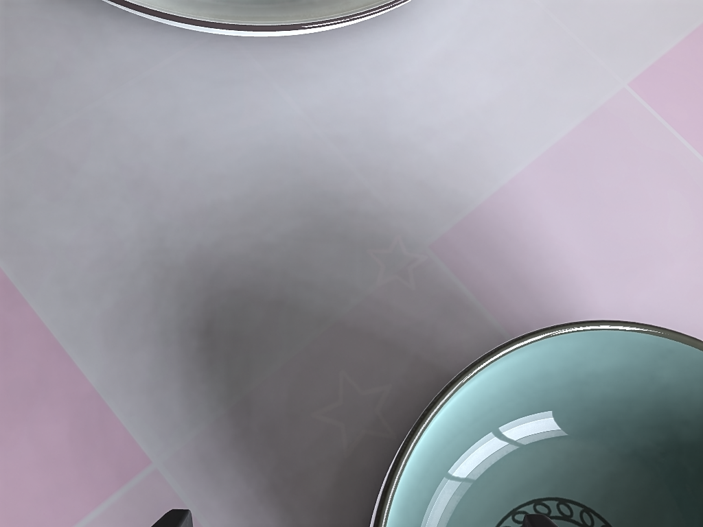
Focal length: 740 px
1. What's the camera's distance to the surface at (645,88), in cm?
25.3
2. How distant is the surface at (489,393) from the surface at (320,266), in cm?
6.3
3. Pick the farther one: the surface at (489,393) or the surface at (614,121).
surface at (614,121)
4. Find the depth of the surface at (469,385). Use cm.
15.9
